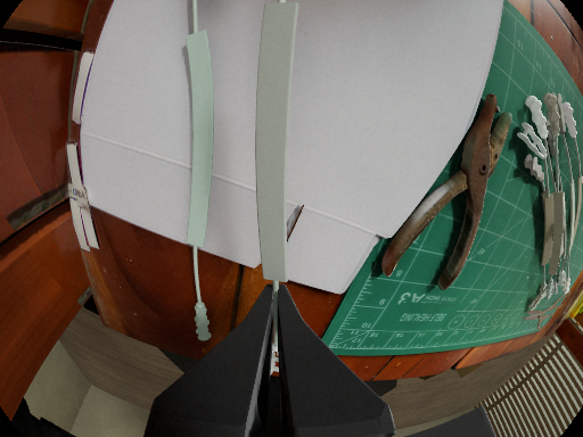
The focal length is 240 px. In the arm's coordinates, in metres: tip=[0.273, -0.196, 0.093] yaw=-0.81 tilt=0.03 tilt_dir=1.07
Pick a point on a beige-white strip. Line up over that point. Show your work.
Beige-white strip: at (559, 214)
Spot straight below the gripper: (277, 255)
Gap right in the image ≈ 0.230 m
Gap up in the image ≈ 0.042 m
Image right, in the arm's axes = (cos(yaw), sin(yaw)) = (cos(-0.81), sin(-0.81)) = (0.689, -0.724)
Image up, in the arm's axes = (-sin(yaw), cos(yaw)) = (0.724, 0.689)
Move = gap right * image right + gap up * image up = 0.230 * (0.689, -0.724) + 0.042 * (0.724, 0.689) = (0.189, -0.138) m
New position = tip + move = (0.273, -0.196) + (0.189, -0.138) = (0.462, -0.334) m
Length of the move = sqrt(0.189^2 + (-0.138)^2) = 0.234 m
Lined up already (within 0.02 m)? 0.234 >= 0.02, so no
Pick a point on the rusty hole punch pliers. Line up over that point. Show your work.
Rusty hole punch pliers: at (475, 163)
Spot straight below the gripper: (277, 255)
Gap right in the image ≈ 0.103 m
Gap up in the image ≈ 0.066 m
Image right, in the arm's axes = (cos(yaw), sin(yaw)) = (cos(-0.81), sin(-0.81)) = (0.689, -0.724)
Image up, in the arm's axes = (-sin(yaw), cos(yaw)) = (0.724, 0.689)
Move = gap right * image right + gap up * image up = 0.103 * (0.689, -0.724) + 0.066 * (0.724, 0.689) = (0.119, -0.029) m
New position = tip + move = (0.273, -0.196) + (0.119, -0.029) = (0.392, -0.225) m
Length of the move = sqrt(0.119^2 + (-0.029)^2) = 0.122 m
Lined up already (within 0.02 m)? 0.122 >= 0.02, so no
